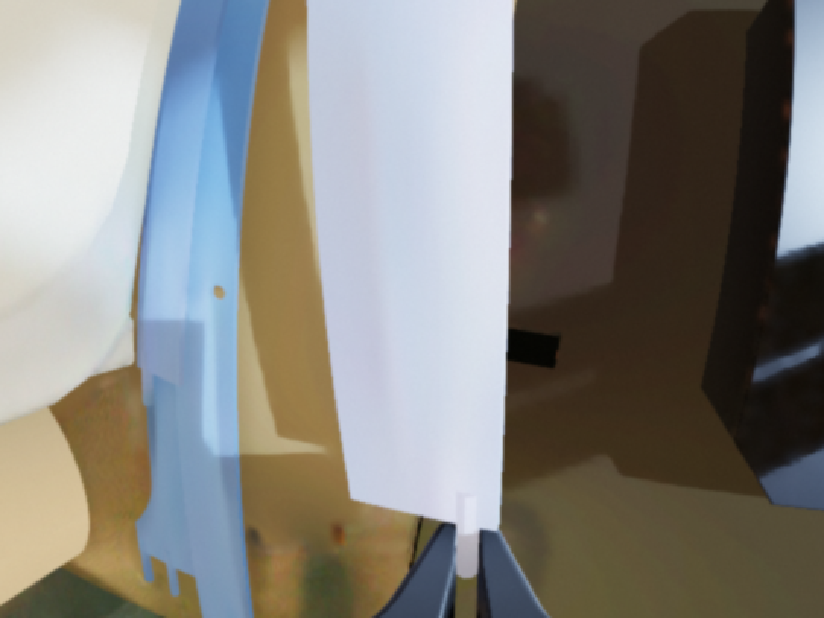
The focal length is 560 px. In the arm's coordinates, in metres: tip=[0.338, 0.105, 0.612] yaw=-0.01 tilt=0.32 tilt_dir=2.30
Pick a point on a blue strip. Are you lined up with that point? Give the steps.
Blue strip: at (228, 574)
Where the gripper would land: (584, 282)
Error right in the image ≈ -0.114 m
Error up in the image ≈ -0.077 m
Image right, in the arm's axes = (cos(yaw), sin(yaw)) = (cos(-0.01), sin(-0.01)) = (1.000, -0.010)
Image up, in the arm's axes = (-sin(yaw), cos(yaw)) = (0.010, 1.000)
Move = error right × image right + error up × image up = -0.114 × (1.000, -0.010) + (-0.077) × (0.010, 1.000) = (-0.115, -0.076) m
New position = tip + move = (0.338, 0.105) + (-0.115, -0.076) = (0.223, 0.029) m
Distance to move = √((-0.115)² + (-0.076)²) = 0.138 m
Lined up (within 0.02 m)? 0.138 ≥ 0.02, so no
